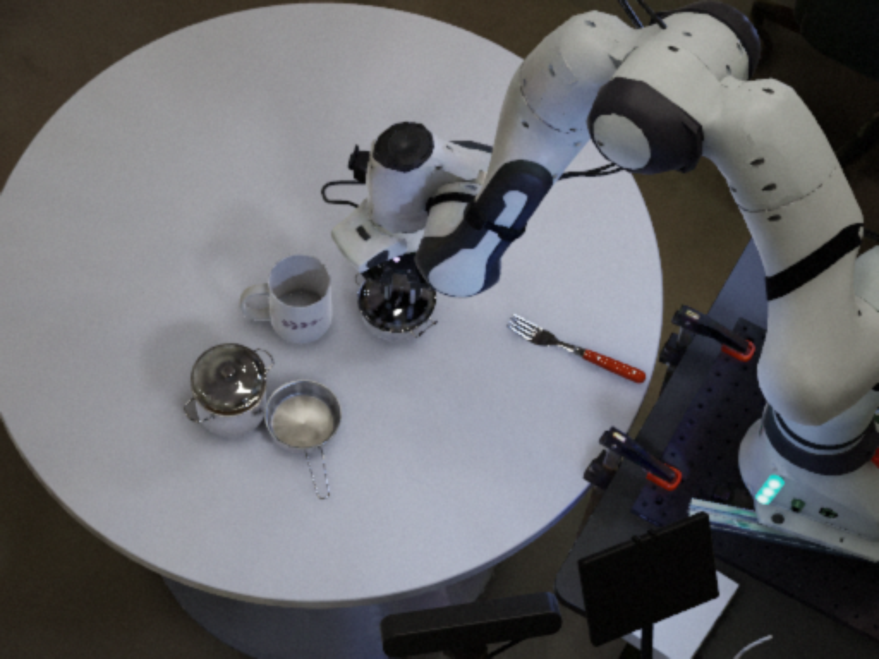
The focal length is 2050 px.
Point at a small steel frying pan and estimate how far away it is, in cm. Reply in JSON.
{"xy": [309, 423], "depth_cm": 263.6}
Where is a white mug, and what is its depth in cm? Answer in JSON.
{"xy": [292, 299], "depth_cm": 271.5}
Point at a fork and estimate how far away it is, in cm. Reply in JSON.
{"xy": [548, 337], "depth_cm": 270.5}
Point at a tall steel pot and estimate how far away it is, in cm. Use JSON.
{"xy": [253, 412], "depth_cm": 258.5}
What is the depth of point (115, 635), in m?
3.262
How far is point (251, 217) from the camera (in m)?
2.780
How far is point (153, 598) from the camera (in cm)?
329.4
